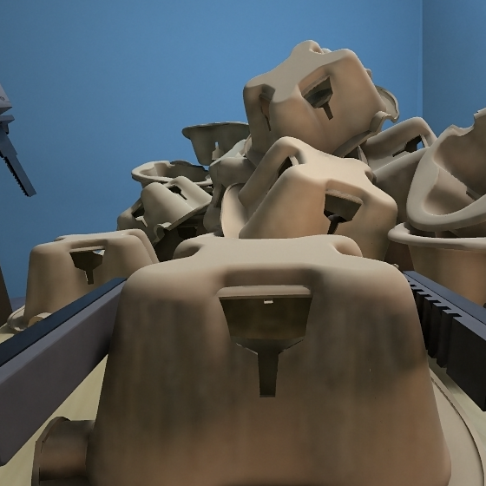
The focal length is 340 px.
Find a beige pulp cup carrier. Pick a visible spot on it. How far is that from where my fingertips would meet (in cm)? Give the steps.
Where the fingertips would meet: at (266, 296), depth ≈ 9.9 cm
Beige pulp cup carrier: at (357, 115), depth ≈ 22.6 cm
Ahead = object depth - fingertip depth = 22.6 - 9.9 = 12.7 cm
Right of the fingertips ≈ 5.7 cm
Down from the fingertips ≈ -11.0 cm
Total distance = √(ahead² + right² + down²) = √(12.7² + 5.7² + (-11.0)²) = 17.7 cm
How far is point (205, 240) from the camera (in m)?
0.11
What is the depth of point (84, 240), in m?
0.22
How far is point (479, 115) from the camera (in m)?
0.20
